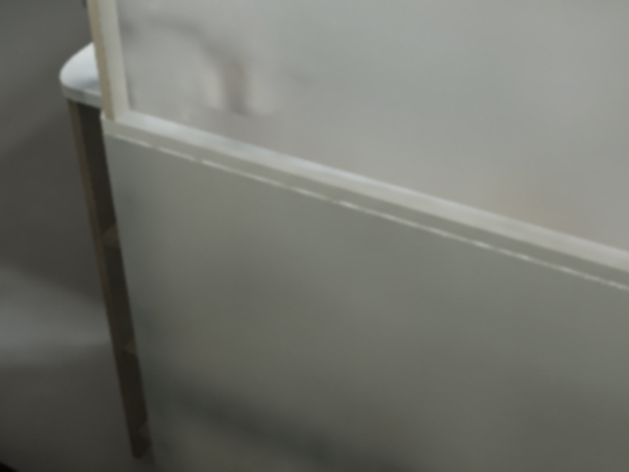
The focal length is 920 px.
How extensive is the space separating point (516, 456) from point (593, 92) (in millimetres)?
330

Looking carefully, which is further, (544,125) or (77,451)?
(77,451)

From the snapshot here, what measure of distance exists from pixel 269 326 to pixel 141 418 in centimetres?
39.8

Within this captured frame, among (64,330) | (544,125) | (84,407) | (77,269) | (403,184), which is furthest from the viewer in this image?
(77,269)

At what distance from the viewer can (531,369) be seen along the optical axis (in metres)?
0.706

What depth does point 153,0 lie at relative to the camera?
0.701 metres

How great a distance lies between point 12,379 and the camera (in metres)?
1.276

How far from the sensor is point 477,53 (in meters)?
0.602

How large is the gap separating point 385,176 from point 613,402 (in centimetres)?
23.6

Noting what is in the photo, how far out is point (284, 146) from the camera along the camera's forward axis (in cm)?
72.4

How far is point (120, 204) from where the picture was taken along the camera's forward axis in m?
0.815

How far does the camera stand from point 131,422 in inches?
44.37

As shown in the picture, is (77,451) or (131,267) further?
(77,451)

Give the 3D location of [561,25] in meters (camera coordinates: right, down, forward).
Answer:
(0.150, -0.128, 0.566)

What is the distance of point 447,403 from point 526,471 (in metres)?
0.086

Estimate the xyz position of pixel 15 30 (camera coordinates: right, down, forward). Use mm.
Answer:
(-691, -475, 2110)

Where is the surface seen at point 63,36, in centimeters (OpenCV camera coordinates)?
(-57.3, -45.4, 208.5)

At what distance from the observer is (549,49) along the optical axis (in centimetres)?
57.9

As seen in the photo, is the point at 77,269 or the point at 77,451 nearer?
the point at 77,451

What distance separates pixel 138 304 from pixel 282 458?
0.213 meters

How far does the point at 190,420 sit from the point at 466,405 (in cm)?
33.1

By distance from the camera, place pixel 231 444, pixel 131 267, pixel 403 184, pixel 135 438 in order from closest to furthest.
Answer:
pixel 403 184, pixel 131 267, pixel 231 444, pixel 135 438

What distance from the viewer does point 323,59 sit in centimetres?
66.0
